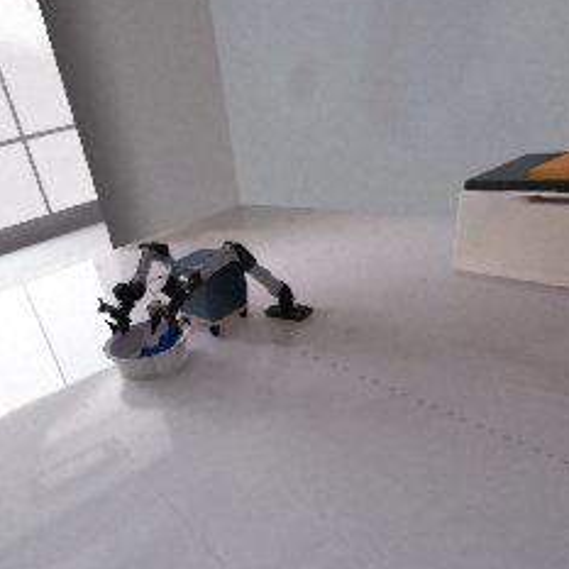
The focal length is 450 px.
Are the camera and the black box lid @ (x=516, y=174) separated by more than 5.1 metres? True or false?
False.
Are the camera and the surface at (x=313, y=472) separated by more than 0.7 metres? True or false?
True.
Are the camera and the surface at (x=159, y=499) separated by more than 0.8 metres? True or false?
True.
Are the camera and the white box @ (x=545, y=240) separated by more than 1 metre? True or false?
True.
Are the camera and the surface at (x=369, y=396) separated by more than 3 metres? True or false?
False.
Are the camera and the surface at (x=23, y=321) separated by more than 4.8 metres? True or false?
False.
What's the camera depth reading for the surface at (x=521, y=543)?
Around 0.95 metres.
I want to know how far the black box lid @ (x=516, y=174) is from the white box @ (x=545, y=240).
Estimated: 0.31 metres.
